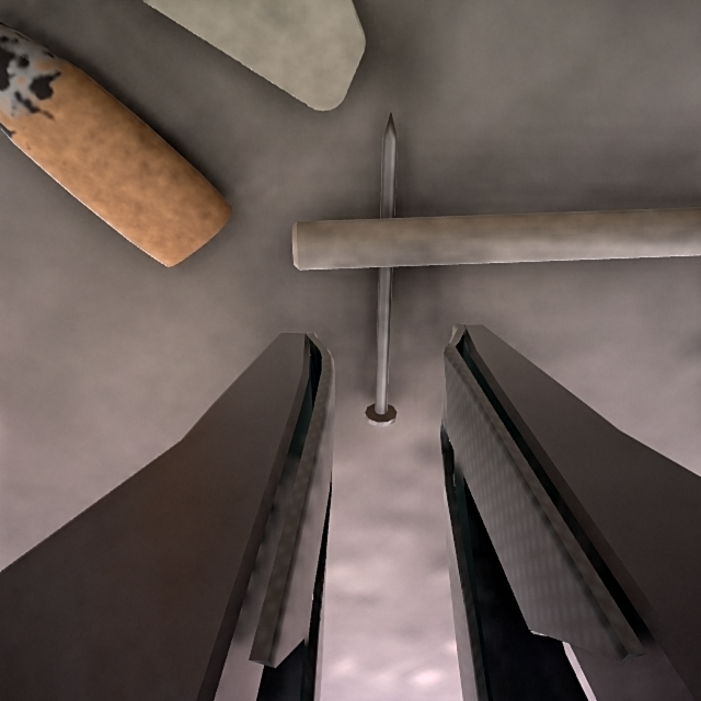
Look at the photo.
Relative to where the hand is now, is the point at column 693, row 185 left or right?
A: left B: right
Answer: B: right
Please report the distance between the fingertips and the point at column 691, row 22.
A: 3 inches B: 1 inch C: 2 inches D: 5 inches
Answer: C: 2 inches
